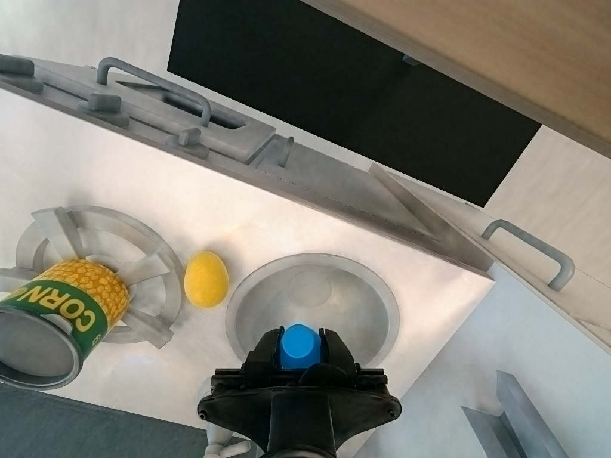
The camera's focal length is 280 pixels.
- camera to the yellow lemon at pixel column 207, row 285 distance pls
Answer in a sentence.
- It's about 20.0 cm away.
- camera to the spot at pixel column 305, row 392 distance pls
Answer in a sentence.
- It's about 13.6 cm away.
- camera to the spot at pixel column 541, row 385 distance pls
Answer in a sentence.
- It's about 18.0 cm away.
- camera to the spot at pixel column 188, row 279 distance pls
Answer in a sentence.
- It's about 20.2 cm away.
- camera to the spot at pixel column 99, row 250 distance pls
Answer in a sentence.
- It's about 22.0 cm away.
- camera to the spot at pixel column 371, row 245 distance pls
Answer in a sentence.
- It's about 22.3 cm away.
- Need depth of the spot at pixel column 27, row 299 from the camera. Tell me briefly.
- Estimated at 16.0 cm.
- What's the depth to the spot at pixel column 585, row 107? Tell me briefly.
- Depth: 10.2 cm.
